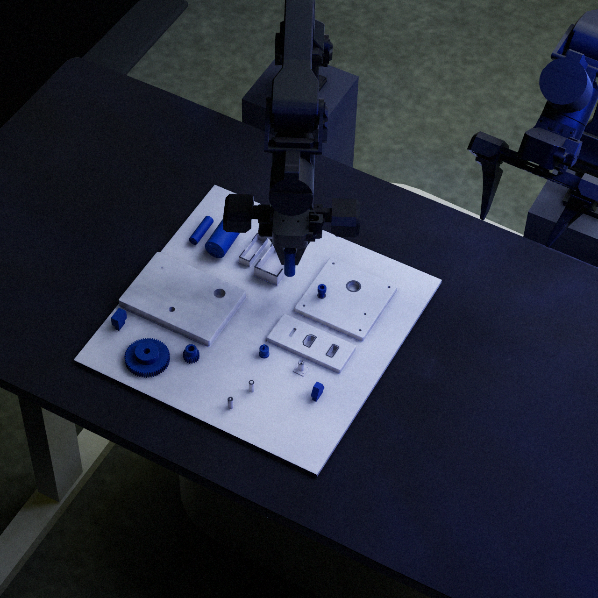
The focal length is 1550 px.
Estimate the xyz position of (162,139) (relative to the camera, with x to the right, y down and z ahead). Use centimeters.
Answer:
(-21.4, -25.0, 243.5)

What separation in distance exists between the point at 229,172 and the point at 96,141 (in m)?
0.220

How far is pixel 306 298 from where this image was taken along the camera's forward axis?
7.274 feet

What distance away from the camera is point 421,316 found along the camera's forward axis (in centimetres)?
222.0

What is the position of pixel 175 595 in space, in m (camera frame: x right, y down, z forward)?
(-0.230, 0.553, 2.893)

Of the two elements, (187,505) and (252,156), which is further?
(187,505)

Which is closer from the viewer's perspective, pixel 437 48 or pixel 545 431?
pixel 545 431

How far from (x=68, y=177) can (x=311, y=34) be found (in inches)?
20.51

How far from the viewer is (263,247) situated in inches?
89.92

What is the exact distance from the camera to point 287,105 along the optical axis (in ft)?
6.588

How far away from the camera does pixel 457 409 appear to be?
6.950 feet

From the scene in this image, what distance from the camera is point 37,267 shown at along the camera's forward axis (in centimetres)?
226.4

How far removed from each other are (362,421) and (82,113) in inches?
28.66

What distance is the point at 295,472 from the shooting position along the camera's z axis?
80.71 inches

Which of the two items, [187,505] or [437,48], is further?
[437,48]

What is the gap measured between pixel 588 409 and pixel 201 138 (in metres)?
0.751

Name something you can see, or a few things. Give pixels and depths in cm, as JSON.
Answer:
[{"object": "blue large gear", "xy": [157, 353], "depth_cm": 213.6}, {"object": "blue thick cylinder", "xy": [222, 241], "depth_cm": 225.3}]

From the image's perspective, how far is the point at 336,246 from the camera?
7.519 feet
